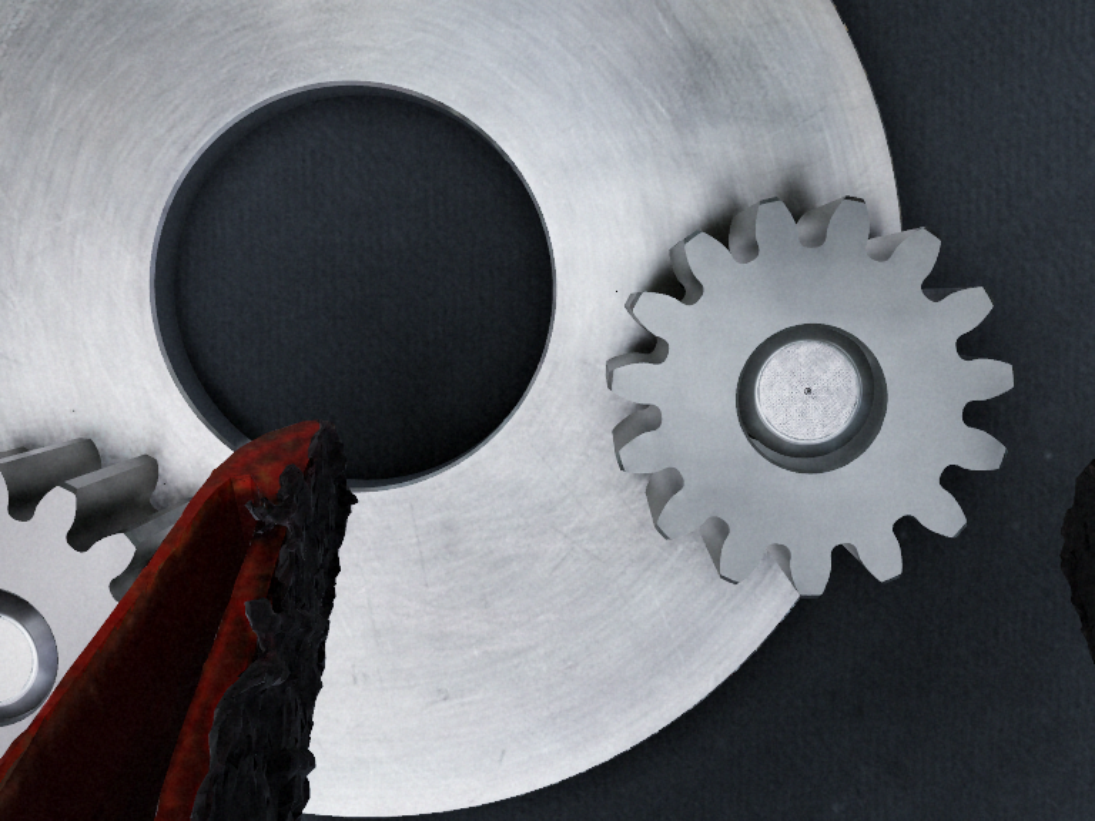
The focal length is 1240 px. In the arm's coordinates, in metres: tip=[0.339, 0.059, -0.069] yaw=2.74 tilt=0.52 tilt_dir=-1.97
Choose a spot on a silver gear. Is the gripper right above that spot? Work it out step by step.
Silver gear: pixel (692, 462)
Spot straight below the gripper: (689, 469)
Gap right in the image ≈ 0.001 m
Gap up in the image ≈ 0.000 m
Image right, in the arm's axes = (cos(yaw), sin(yaw)) = (cos(2.74), sin(2.74)) = (-0.920, 0.391)
Image up, in the arm's axes = (-sin(yaw), cos(yaw)) = (-0.391, -0.920)
Move = gap right · image right + gap up · image up = 0.001 · (-0.920, 0.391) + 0.000 · (-0.391, -0.920) = (-0.001, 0.000) m
Goal = tip + move = (0.339, 0.059) + (-0.001, 0.000) = (0.338, 0.059) m
Distance to move = √((-0.001)² + 0.000²) = 0.001 m
Lined up (within 0.02 m)? 0.001 < 0.02, so yes
